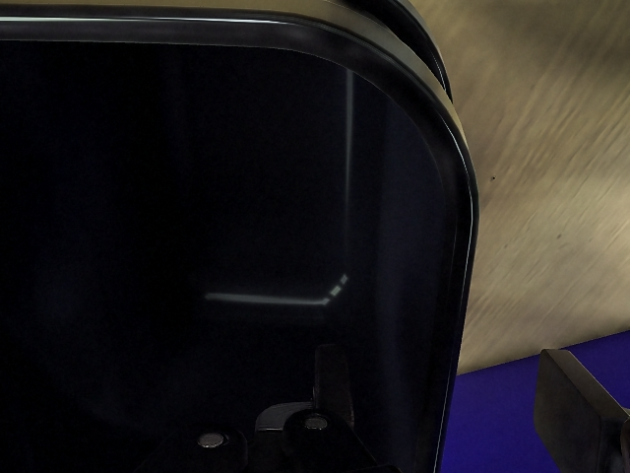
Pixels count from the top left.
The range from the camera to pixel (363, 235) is 29.5 cm.
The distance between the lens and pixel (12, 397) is 19.3 cm.
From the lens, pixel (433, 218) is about 12.9 cm away.
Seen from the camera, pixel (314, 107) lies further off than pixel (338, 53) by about 17.4 cm.
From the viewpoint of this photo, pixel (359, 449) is 11.0 cm away.
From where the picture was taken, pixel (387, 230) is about 23.6 cm away.
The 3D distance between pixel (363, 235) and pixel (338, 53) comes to 19.9 cm.
